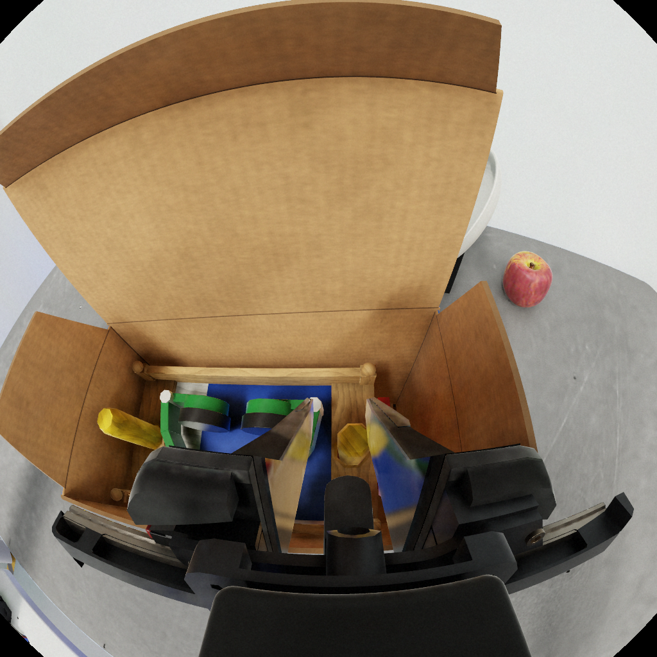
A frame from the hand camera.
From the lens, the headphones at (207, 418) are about 165mm away.
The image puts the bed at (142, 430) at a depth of 165mm.
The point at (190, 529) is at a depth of 54mm.
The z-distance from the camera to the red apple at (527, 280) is 314mm.
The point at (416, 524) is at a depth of 71mm.
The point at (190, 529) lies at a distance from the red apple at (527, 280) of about 397mm.
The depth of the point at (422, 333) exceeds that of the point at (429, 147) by 99mm.
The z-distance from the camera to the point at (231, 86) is 67mm.
